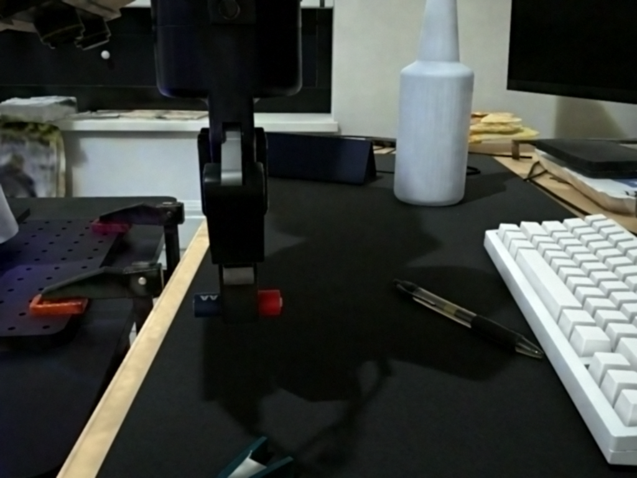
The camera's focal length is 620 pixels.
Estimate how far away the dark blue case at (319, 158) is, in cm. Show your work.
Real size ≈ 6.8 cm
Opposite edges: (317, 181), (322, 135)
Apparent size = √((322 - 317)² + (181 - 135)²) = 46 px
Depth = focal length · real size / apparent size = 620 · 6.8 / 46 = 91.7 cm
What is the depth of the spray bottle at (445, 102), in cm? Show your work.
Real size ≈ 8.4 cm
Opposite edges: (398, 99), (472, 105)
Apparent size = √((472 - 398)² + (105 - 99)²) = 74 px
Depth = focal length · real size / apparent size = 620 · 8.4 / 74 = 70.4 cm
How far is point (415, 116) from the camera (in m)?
0.714
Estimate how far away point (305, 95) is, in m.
1.459
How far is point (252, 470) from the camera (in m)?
0.276
